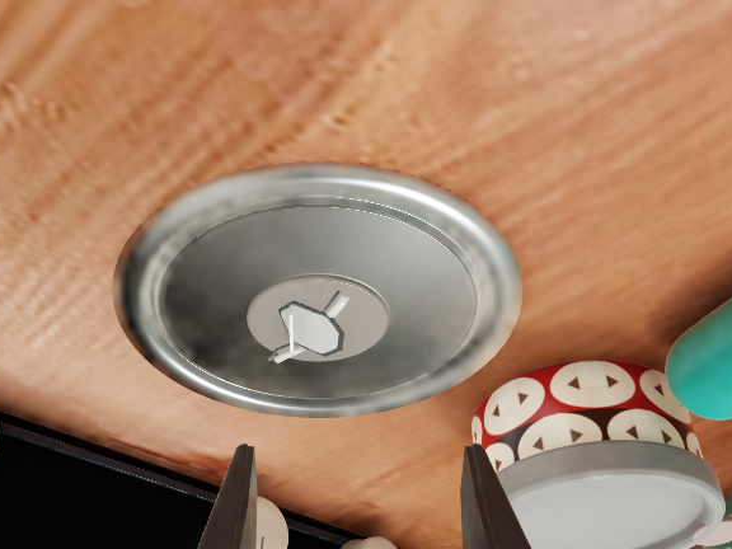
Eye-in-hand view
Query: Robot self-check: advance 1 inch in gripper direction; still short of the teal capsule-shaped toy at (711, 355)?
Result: yep
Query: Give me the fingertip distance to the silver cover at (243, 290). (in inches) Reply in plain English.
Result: The gap between the jaw tips and the silver cover at (243, 290) is about 2.8 inches.
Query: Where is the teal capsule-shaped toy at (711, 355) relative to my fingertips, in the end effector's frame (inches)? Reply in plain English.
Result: The hand-frame displacement from the fingertips to the teal capsule-shaped toy at (711, 355) is 3.4 inches to the right, 0.7 inches down and 2.2 inches forward.
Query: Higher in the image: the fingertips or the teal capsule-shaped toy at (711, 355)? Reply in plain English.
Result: In the image, the teal capsule-shaped toy at (711, 355) appears higher than the fingertips.
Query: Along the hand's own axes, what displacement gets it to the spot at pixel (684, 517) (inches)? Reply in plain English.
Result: To land the fingertips on the spot at pixel (684, 517), translate the gripper 3.7 inches to the right, 3.1 inches down and 2.4 inches forward.
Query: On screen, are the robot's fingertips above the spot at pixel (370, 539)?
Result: Yep.
